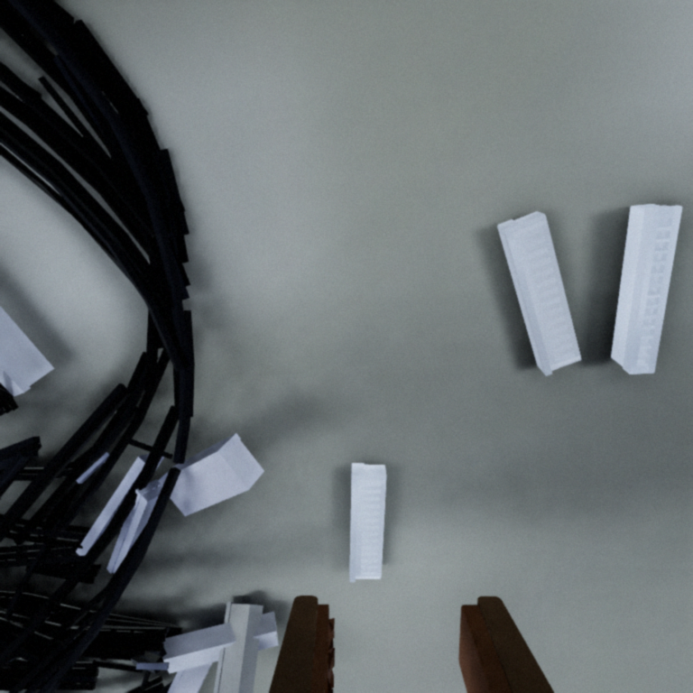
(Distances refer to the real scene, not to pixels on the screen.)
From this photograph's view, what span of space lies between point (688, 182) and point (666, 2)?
2.9cm

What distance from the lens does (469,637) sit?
8.3 cm

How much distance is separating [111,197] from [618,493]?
124 mm

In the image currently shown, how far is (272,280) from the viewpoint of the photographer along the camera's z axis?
0.312 ft

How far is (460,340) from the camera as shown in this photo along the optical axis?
0.328 ft

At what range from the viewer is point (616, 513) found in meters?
0.117

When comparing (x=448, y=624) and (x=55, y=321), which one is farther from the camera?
(x=448, y=624)

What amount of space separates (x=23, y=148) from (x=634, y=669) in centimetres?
18.9

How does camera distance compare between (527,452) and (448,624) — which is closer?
(527,452)

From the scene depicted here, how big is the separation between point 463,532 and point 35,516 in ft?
0.310

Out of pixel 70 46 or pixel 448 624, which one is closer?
pixel 70 46

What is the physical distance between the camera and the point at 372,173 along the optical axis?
88 mm

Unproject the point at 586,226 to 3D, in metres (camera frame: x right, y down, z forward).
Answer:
(0.044, -0.022, 0.091)

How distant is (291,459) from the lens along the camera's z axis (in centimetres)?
11.1

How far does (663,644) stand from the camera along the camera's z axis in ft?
0.441

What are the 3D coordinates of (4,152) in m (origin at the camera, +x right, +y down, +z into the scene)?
(-0.056, -0.032, 0.081)

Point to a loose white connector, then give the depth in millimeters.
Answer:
(535,239), 88 millimeters

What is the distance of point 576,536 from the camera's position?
0.393 ft
